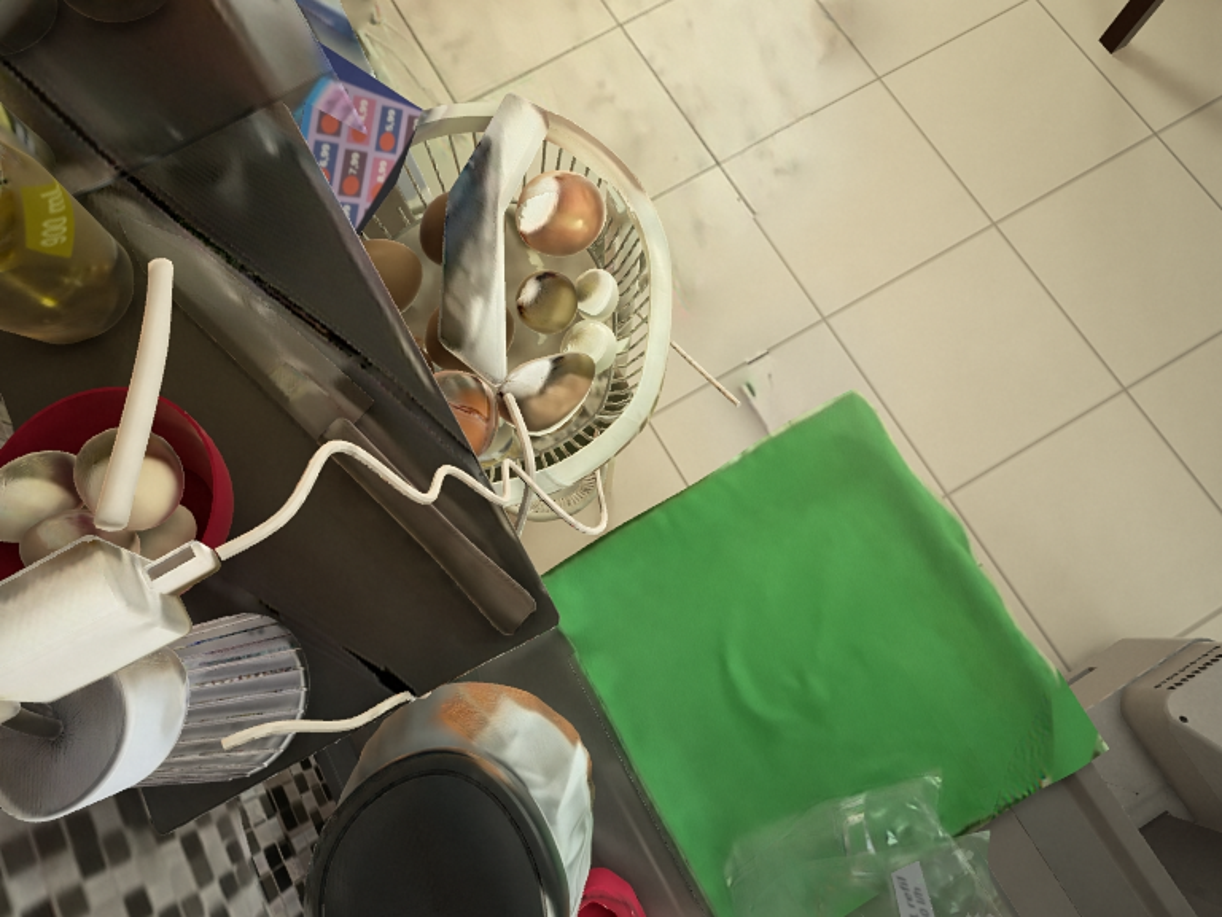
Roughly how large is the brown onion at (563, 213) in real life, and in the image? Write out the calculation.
Physical span ≈ 7.3 cm
Edge pixels: (515, 213), (606, 213)
Apparent span = 606 - 515 = 91 px
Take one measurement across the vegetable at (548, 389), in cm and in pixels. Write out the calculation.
Physical span ≈ 5.2 cm
Edge pixels: (523, 364), (572, 413)
Apparent span = √((572 - 523)² + (413 - 364)²) = 69 px
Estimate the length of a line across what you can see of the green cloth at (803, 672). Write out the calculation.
Physical span ≈ 35.3 cm
Edge pixels: (638, 772), (983, 565)
Apparent span = √((983 - 638)² + (772 - 565)²) = 402 px
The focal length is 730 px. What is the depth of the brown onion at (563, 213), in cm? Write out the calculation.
Distance = focal length · physical span / apparent span = 730 · 7.3 / 91 = 58.6 cm
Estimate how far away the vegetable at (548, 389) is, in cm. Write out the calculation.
Distance = focal length · physical span / apparent span = 730 · 5.2 / 69 = 55.0 cm
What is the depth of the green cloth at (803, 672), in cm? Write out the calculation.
Distance = focal length · physical span / apparent span = 730 · 35.3 / 402 = 64.1 cm
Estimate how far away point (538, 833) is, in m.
0.43
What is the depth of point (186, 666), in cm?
32.0
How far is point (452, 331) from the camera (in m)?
0.54
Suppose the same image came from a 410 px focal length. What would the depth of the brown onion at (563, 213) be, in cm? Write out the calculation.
Distance = focal length · physical span / apparent span = 410 · 7.3 / 91 = 32.9 cm
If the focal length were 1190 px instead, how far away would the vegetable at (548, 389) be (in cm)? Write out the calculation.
Distance = focal length · physical span / apparent span = 1190 · 5.2 / 69 = 89.7 cm
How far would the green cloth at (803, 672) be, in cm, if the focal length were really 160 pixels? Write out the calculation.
Distance = focal length · physical span / apparent span = 160 · 35.3 / 402 = 14.0 cm
